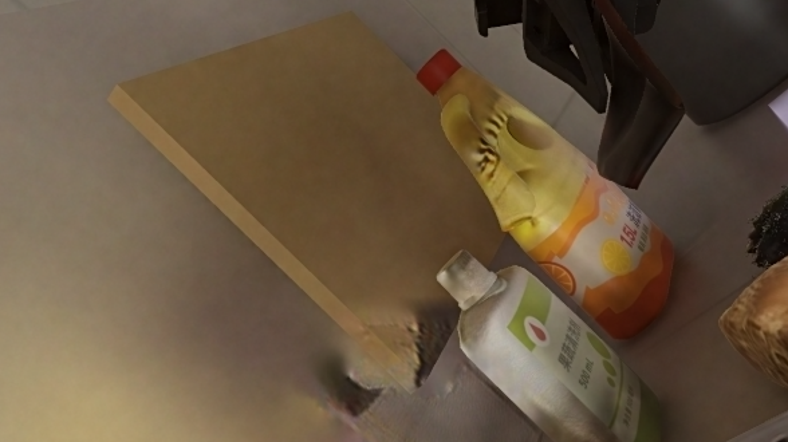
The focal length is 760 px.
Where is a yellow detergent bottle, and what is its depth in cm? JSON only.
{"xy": [496, 143], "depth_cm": 64.3}
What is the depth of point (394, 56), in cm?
89.1
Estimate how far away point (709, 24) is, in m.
0.850
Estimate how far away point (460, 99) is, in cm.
64.3
